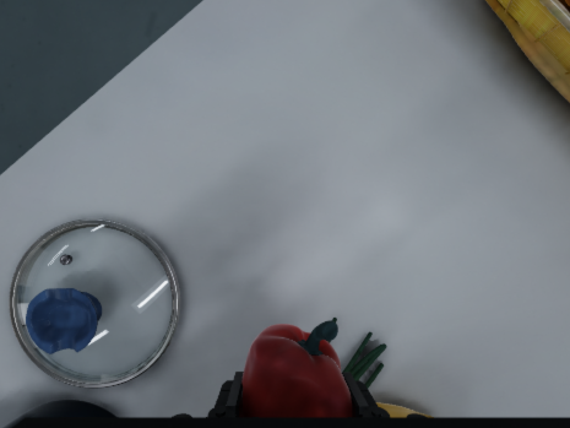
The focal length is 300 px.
Prompt: please estimate depth for the point at 204,351
Use m.
Response: approximately 0.303 m

Prompt: Estimate, in the real 3D scene, the distance from the point at 222,90 to the glass pot lid @ 108,317. Use m.
Response: approximately 0.253 m

Prompt: Not the pixel distance, the real one: how far is the point at 204,351 from the green onion @ 363,364? Use m.
Response: approximately 0.164 m

Prompt: Camera distance of the point at 235,239? Use m.
Response: approximately 0.306 m

Prompt: Camera distance of the green onion @ 363,364? Use m.
Response: approximately 0.294 m

